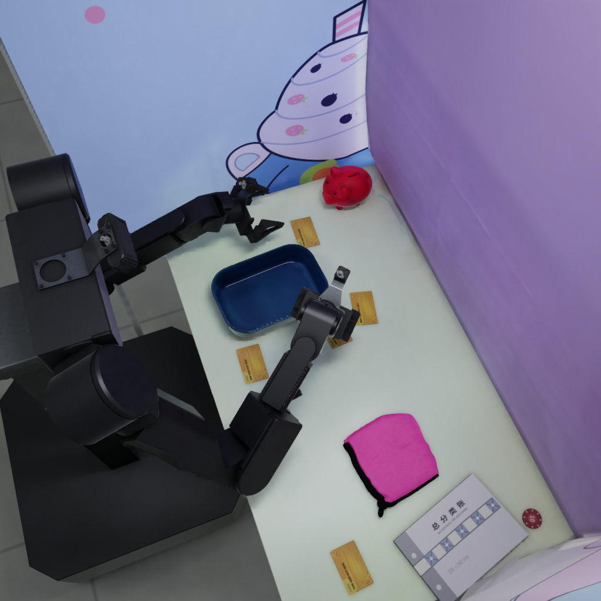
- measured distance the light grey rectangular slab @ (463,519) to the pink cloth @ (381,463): 0.20 meters.
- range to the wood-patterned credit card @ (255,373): 1.39 meters.
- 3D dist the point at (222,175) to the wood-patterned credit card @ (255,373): 0.48 meters.
